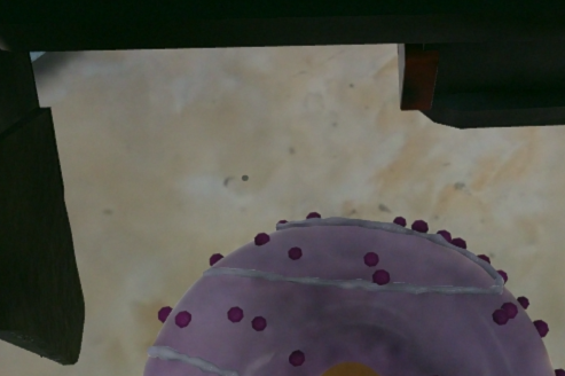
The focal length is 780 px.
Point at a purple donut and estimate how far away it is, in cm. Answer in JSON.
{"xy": [441, 352], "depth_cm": 11.5}
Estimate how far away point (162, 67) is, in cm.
30.4
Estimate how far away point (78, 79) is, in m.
0.302
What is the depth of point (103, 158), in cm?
28.8
